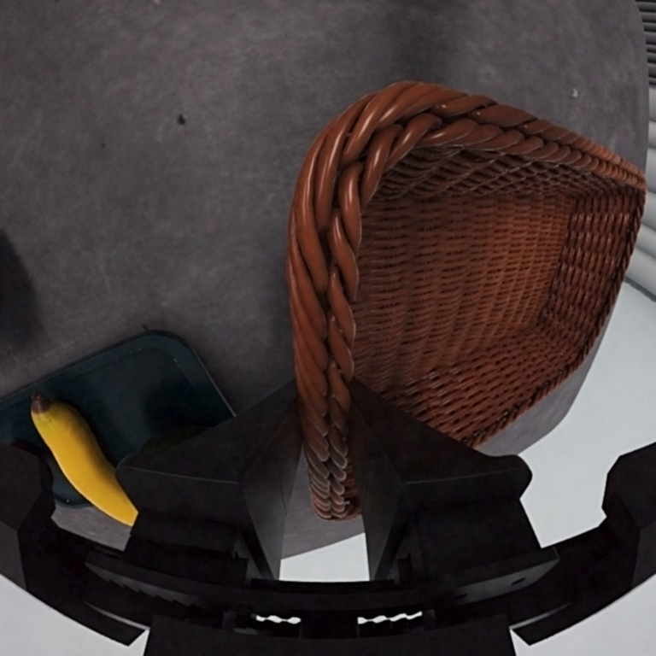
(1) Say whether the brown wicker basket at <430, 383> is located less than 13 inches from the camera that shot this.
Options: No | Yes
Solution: Yes
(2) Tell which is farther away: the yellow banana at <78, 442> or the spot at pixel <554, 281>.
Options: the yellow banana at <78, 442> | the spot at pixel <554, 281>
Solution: the spot at pixel <554, 281>
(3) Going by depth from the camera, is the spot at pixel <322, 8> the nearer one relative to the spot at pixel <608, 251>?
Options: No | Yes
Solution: Yes
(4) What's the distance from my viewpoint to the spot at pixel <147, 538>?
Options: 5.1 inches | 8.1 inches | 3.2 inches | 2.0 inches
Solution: 2.0 inches
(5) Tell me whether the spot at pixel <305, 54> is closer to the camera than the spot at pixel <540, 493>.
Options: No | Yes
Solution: Yes
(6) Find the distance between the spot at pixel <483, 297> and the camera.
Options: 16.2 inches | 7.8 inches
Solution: 7.8 inches
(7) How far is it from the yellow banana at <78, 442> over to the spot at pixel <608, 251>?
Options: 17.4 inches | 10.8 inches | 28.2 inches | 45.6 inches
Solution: 17.4 inches
